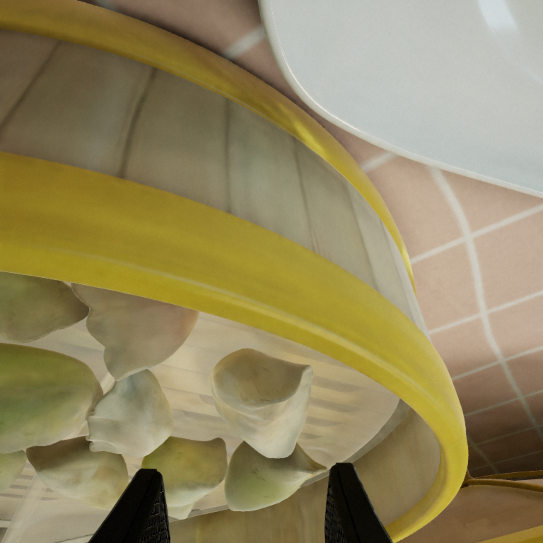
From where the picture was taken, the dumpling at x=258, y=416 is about 12.8 cm away.
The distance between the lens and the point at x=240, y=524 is 24.3 cm.
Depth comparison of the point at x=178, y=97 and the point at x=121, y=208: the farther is the point at x=178, y=97.
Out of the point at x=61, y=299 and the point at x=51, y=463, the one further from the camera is the point at x=51, y=463.
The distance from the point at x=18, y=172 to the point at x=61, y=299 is 4.9 cm.
